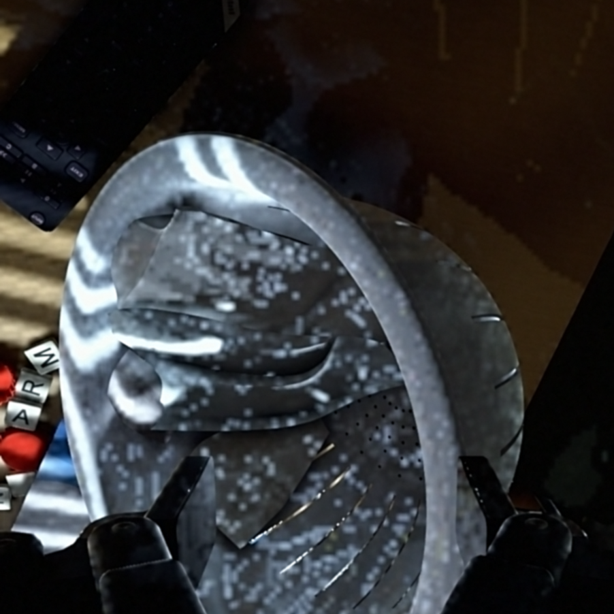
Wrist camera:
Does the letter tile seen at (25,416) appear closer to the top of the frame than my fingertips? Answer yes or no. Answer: Yes
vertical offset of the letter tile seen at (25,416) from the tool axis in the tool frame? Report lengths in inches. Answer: 2.4 in down
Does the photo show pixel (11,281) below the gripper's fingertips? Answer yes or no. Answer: No
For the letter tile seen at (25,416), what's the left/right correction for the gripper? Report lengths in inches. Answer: 7.7 in to the left
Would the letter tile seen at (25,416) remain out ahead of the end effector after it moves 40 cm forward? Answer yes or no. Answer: No
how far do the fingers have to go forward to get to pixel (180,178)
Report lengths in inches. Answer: Around 5.7 in
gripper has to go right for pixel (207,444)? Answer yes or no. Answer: No
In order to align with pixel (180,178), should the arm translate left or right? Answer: Left
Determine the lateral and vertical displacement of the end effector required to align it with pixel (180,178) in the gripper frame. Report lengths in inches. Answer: 2.7 in to the left, 3.1 in up
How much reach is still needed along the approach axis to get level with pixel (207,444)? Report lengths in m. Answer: Around 0.245 m
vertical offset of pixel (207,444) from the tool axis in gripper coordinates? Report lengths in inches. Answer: 2.9 in down
